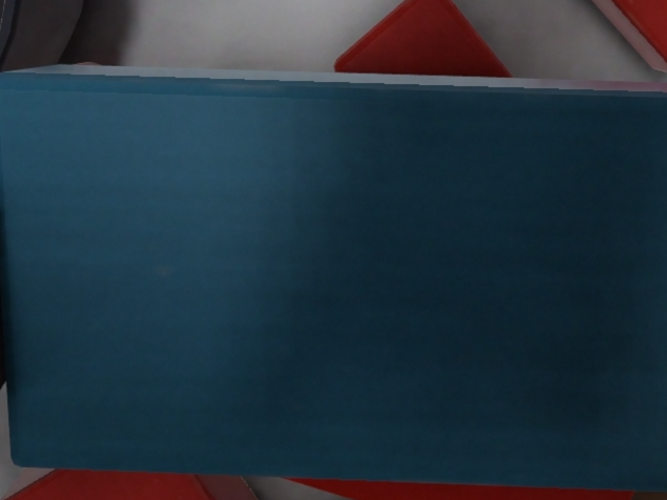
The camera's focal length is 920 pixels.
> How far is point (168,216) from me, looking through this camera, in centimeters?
About 6.5 centimeters
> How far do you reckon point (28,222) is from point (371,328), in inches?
About 1.0 inches
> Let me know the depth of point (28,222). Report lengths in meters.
About 0.065 meters
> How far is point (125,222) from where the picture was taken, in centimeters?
About 6.5 centimeters
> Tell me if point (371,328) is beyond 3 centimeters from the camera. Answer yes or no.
Yes
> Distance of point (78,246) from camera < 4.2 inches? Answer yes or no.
Yes
